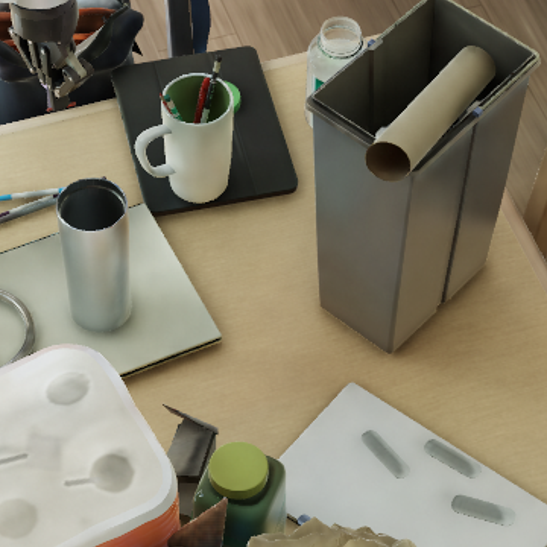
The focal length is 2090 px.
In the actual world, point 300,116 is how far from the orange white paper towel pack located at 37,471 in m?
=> It's about 0.83 m.
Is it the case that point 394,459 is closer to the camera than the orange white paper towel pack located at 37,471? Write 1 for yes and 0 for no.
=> 0
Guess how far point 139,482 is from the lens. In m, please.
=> It's about 1.99 m away.
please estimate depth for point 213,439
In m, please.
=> Close to 2.26 m.
